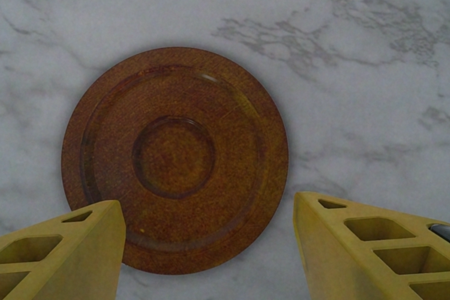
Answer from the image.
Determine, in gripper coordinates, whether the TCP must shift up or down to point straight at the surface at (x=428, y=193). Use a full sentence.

In the end effector's frame, the vertical direction toward the surface at (x=428, y=193) is down.

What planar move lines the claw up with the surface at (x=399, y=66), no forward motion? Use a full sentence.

Pointing the fingers straight at the surface at (x=399, y=66) calls for a shift of 101 millimeters to the right and 12 millimeters up.

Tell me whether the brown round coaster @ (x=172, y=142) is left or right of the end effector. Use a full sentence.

Measured against the claw, the brown round coaster @ (x=172, y=142) lies left.

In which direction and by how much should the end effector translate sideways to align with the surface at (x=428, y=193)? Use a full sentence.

Measured left/right from the fingertips, the surface at (x=428, y=193) sits 112 millimeters to the right.

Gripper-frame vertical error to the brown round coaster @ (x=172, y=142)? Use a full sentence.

For the arm to point straight at the brown round coaster @ (x=172, y=142), its up/down shift in the gripper's own frame is 17 millimeters down.

